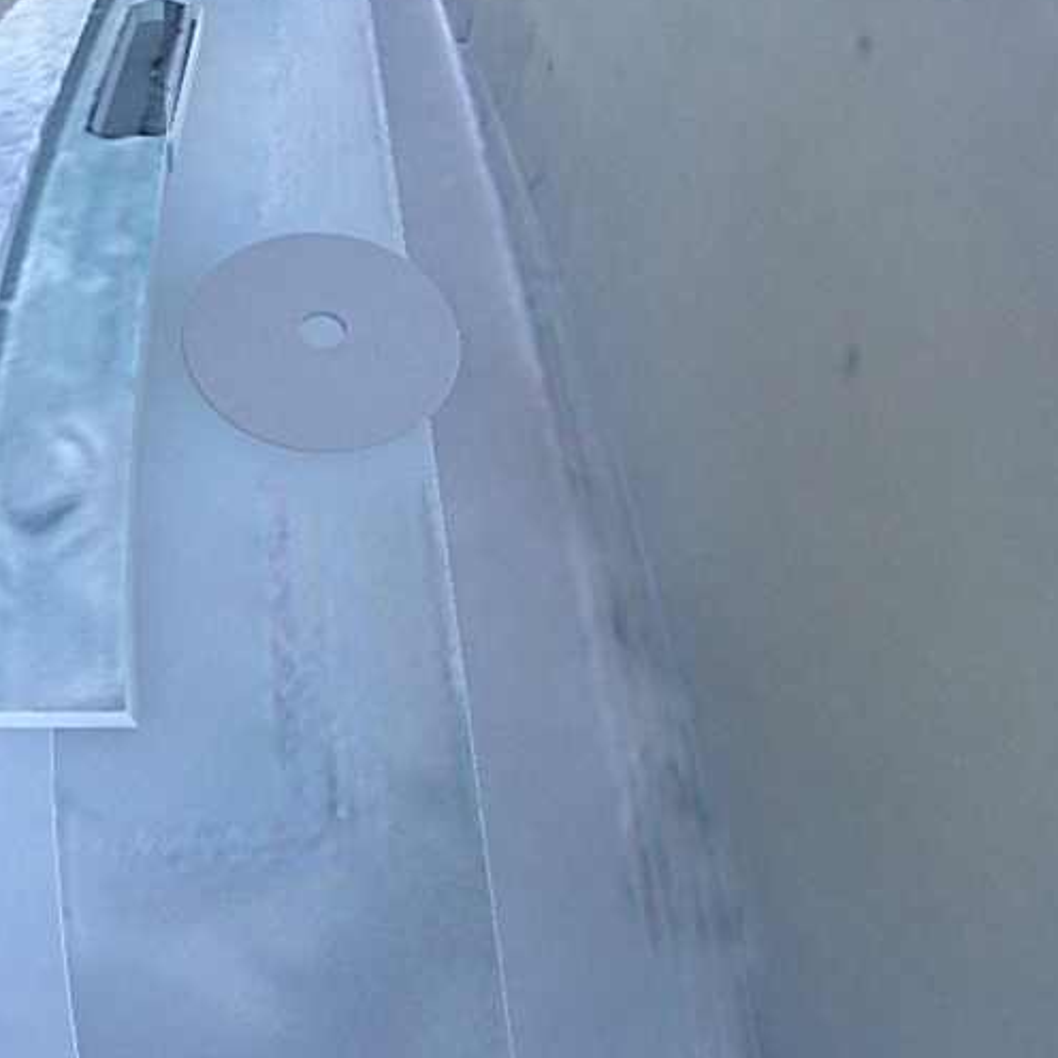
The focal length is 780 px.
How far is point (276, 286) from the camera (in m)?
0.265
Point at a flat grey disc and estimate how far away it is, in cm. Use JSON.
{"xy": [261, 331], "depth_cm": 25.5}
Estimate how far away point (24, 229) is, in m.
0.236
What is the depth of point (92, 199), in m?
0.246
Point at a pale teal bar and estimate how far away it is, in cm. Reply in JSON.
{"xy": [60, 466], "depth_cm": 19.9}
